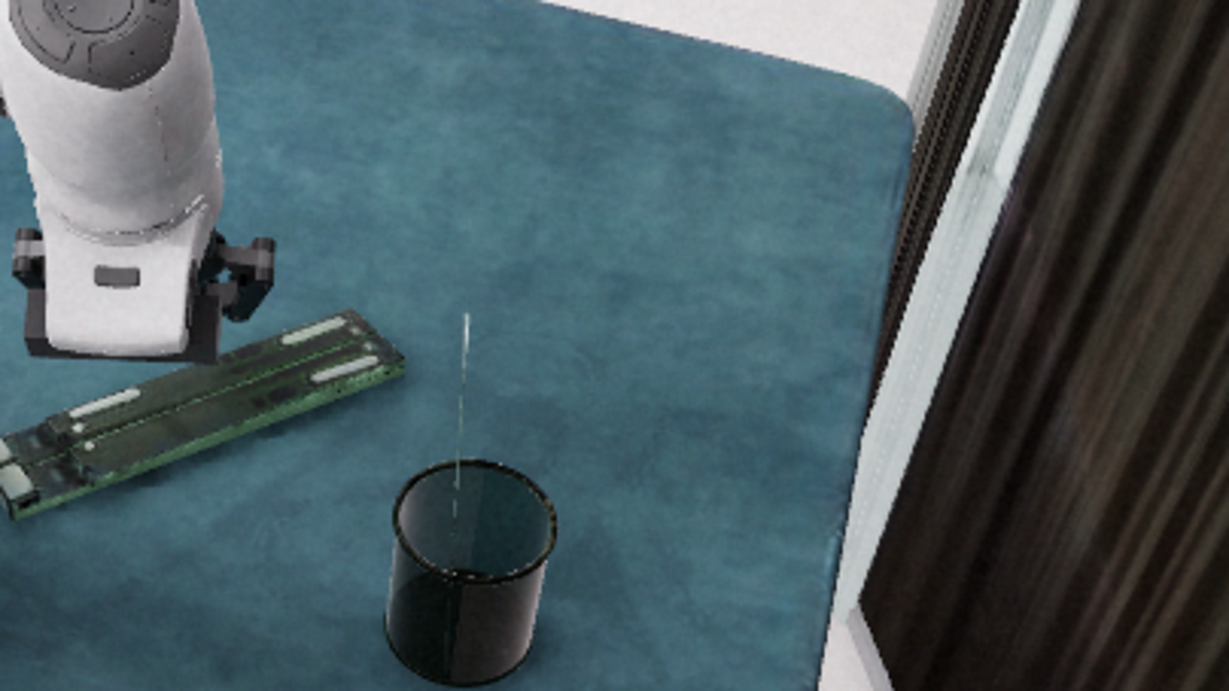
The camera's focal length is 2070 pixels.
Query: From end to end, how long is the dark translucent cup seen at (500, 558)? I need it in meters. Digits only.
Result: 0.13
Query: Looking at the dark translucent cup seen at (500, 558), how wide is it? I need it in meters. Digits only.
Result: 0.08
Query: how far between the long dark flat slab seen at (86, 445) and the dark translucent cup seen at (500, 558)
I need it in meters. Digits only.
Result: 0.26
